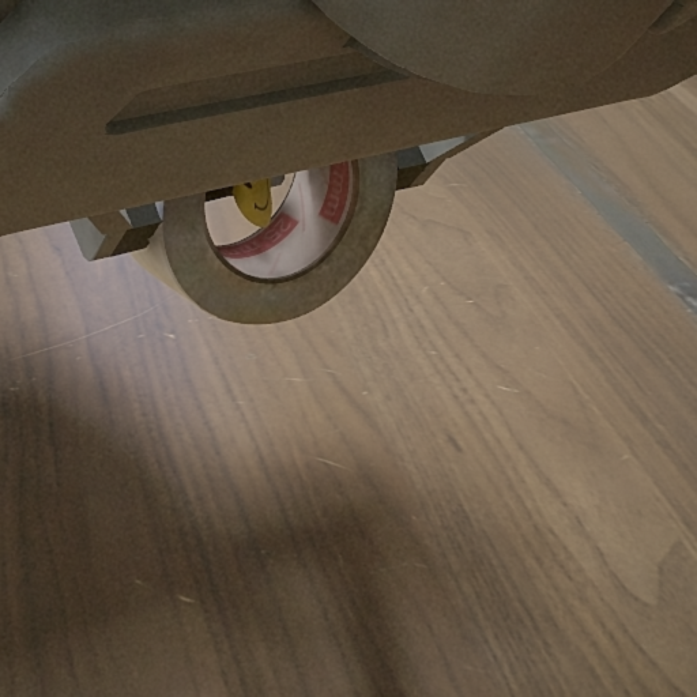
1. So how far away from us is pixel x=185, y=74 in this picture? [m]
About 0.322 meters.
2. camera to pixel x=414, y=504 longer than camera to pixel x=516, y=272?
No.
3. Using depth, how far is pixel x=633, y=281 from pixel x=414, y=504? [m]
About 0.216 meters.
4. From where the camera stands, is pixel x=466, y=566 or pixel x=579, y=302 closer?
Pixel x=466, y=566.
5. Please estimate how far pixel x=52, y=316 lies from pixel x=185, y=74. [m]
About 0.444 meters.
6. Estimate how far from the lens pixel x=633, y=281 is. [m]
About 0.781 meters.
7. Where along the depth axis is pixel x=52, y=316, counting from the camera? [m]
About 0.754 meters.
